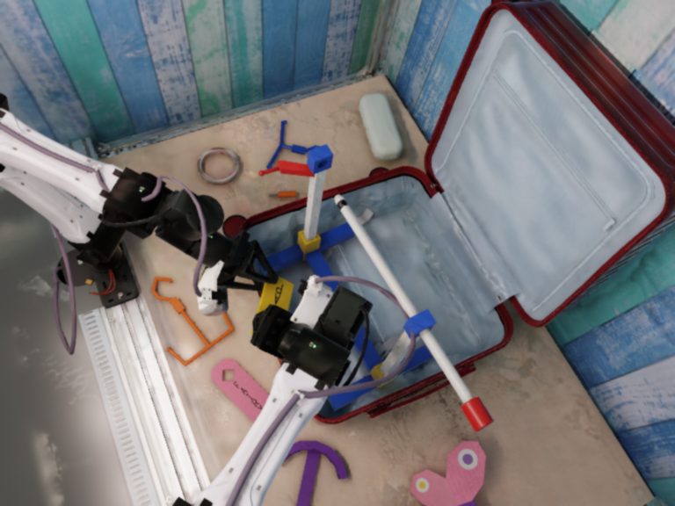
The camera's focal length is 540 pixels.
foreground pick, the rail near 475,406 vs the pink tag near 235,389 ... The rail
depth reading for the purple cradle near 313,452 ... 971 millimeters
estimated depth of the butterfly wings near 471,461 ... 939 millimeters
depth to the light green glasses case near 381,110 ... 1272 millimeters
the orange hanger near 178,309 distance from lens ... 1055 millimeters
the spot at pixel 407,204 camera depth ... 1196 millimeters
depth at the spot at pixel 638,376 ... 967 millimeters
the spot at pixel 162,322 depth estimate ... 1051 millimeters
